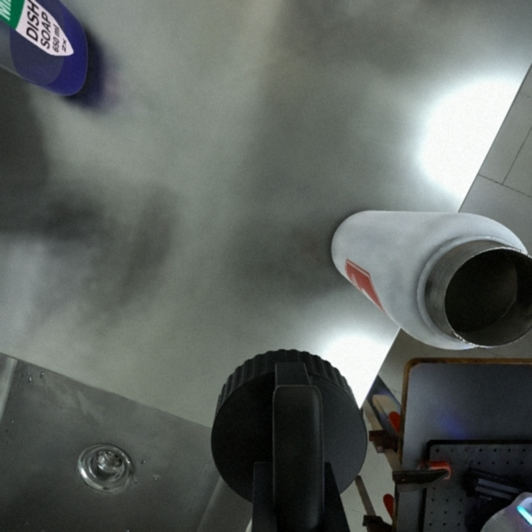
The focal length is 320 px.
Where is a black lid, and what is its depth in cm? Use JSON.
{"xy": [307, 399], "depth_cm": 9.5}
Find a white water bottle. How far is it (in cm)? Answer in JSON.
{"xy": [449, 297], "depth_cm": 27.1}
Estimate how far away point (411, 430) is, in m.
0.57
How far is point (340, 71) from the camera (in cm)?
36.4
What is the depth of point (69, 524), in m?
0.78
